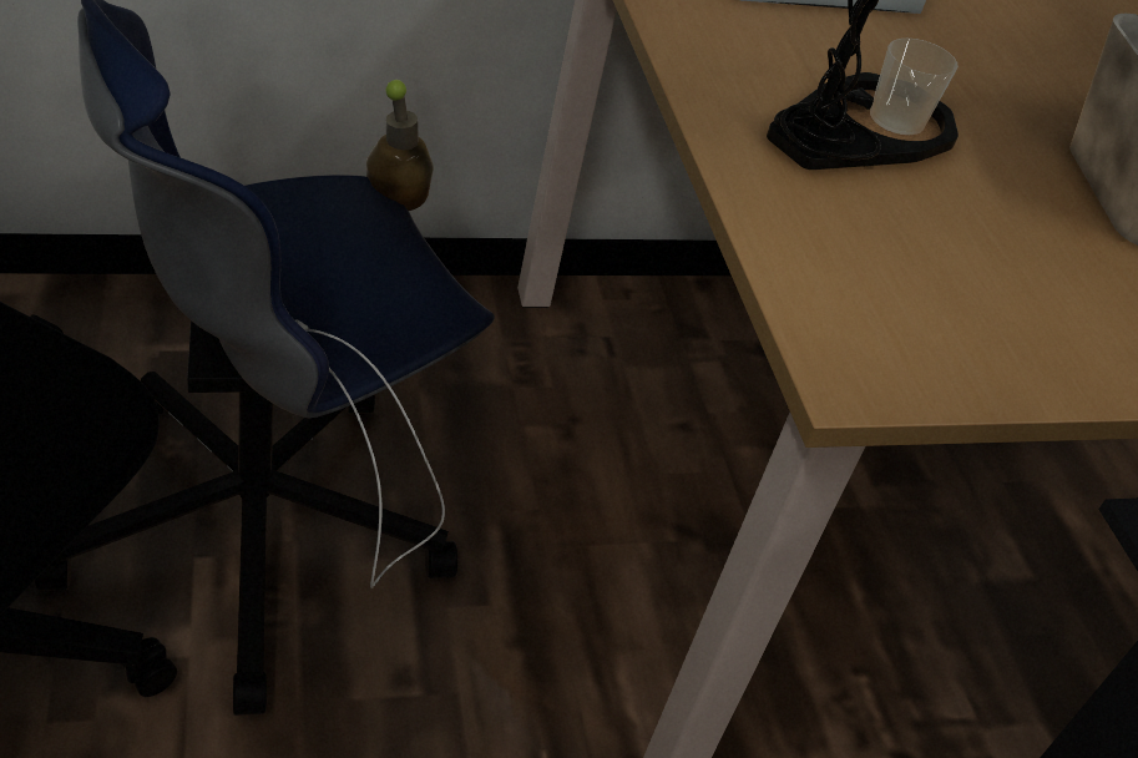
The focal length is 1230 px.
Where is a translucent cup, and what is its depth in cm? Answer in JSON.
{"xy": [898, 87], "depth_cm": 129.0}
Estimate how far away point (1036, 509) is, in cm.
196.7
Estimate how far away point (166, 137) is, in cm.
142.7
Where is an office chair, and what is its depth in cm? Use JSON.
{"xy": [373, 289], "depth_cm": 147.8}
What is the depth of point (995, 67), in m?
1.473
